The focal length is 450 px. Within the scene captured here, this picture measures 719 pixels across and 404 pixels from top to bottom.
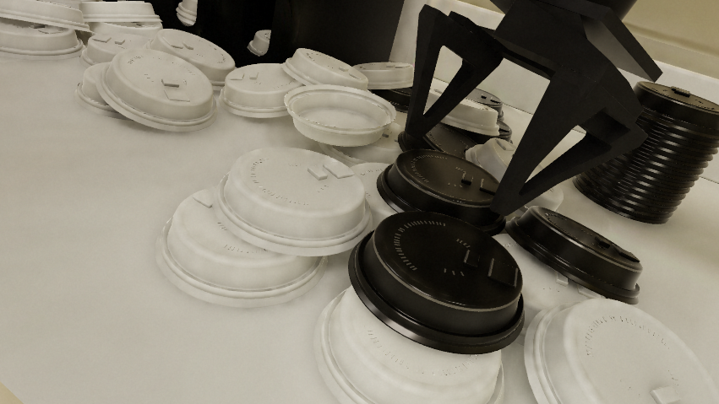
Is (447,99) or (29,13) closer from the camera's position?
(447,99)

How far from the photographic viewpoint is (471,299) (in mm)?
175

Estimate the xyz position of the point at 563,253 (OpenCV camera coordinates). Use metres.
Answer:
(0.109, 0.028, 0.238)

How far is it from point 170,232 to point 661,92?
1.219ft

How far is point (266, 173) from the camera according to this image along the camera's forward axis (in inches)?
8.86

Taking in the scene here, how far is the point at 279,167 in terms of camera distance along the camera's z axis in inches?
9.19

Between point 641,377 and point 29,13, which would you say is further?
point 29,13

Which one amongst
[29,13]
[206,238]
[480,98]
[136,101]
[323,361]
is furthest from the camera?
[480,98]

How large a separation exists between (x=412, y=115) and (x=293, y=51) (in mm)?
186

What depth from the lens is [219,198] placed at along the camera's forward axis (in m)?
0.216

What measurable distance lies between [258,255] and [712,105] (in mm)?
376

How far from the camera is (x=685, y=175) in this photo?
35.3 cm

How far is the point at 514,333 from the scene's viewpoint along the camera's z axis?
18.9 centimetres

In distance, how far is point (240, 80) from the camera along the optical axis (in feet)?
1.240

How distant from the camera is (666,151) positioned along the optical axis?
1.125ft

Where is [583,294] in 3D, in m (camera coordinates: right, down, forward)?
(0.115, 0.048, 0.229)

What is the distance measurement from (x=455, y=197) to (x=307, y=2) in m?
0.262
